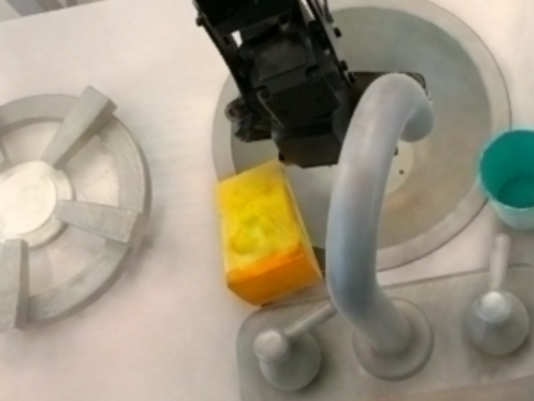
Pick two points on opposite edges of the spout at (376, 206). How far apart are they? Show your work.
Physical size ≈ 10.8 cm
Endpoints: (363, 336), (391, 73)
Size in the image = √((391 - 363)² + (336 - 73)²) = 264 px
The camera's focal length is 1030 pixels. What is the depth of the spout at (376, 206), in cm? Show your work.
Depth = focal length × physical size / size in the image = 1030 × 10.8 / 264 = 42.1 cm
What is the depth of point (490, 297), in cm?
44.7
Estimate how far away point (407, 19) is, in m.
0.58
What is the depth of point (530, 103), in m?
0.54
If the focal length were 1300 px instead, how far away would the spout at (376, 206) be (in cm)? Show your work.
Depth = focal length × physical size / size in the image = 1300 × 10.8 / 264 = 53.2 cm
